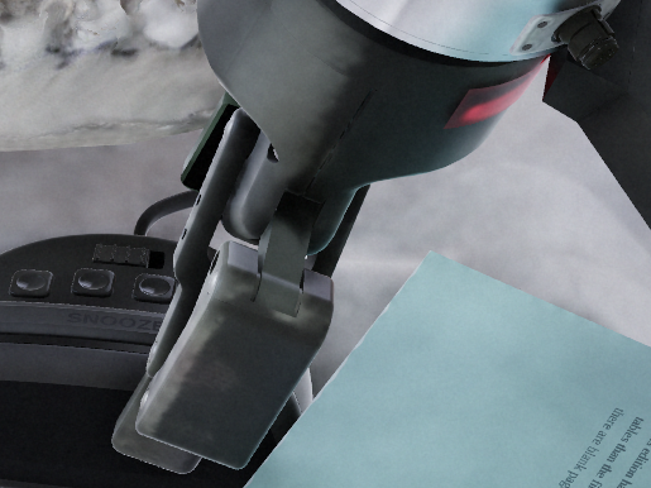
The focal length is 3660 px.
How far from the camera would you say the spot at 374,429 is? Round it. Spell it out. eighty-nine centimetres
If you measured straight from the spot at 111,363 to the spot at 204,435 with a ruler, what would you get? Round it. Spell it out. seven centimetres
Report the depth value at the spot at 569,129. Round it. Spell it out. ninety-nine centimetres
